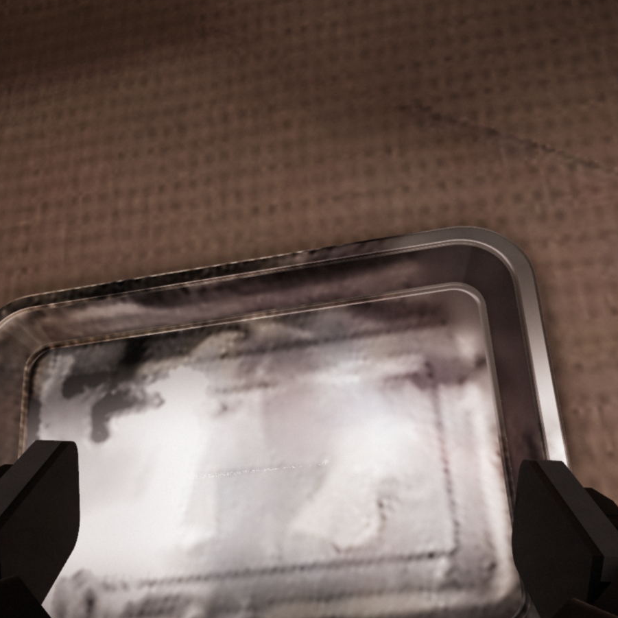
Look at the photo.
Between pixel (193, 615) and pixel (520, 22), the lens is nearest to pixel (193, 615).
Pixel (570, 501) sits 12 centimetres from the camera.
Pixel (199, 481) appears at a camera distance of 32 centimetres.
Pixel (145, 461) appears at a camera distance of 32 centimetres.
